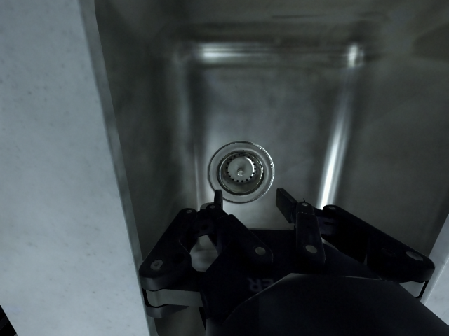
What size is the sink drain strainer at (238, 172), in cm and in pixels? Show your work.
True span ≈ 7.9 cm
Opposite edges: (219, 172), (263, 172)
Apparent span = 263 − 219 = 44 px
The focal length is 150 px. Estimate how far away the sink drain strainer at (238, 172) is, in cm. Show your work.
Distance = focal length × true span / apparent span = 150 × 7.9 / 44 = 26.9 cm
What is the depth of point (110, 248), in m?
0.130
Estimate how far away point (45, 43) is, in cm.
8.9
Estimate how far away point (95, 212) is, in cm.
12.0
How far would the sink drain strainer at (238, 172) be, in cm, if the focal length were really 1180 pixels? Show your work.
Distance = focal length × true span / apparent span = 1180 × 7.9 / 44 = 211.9 cm
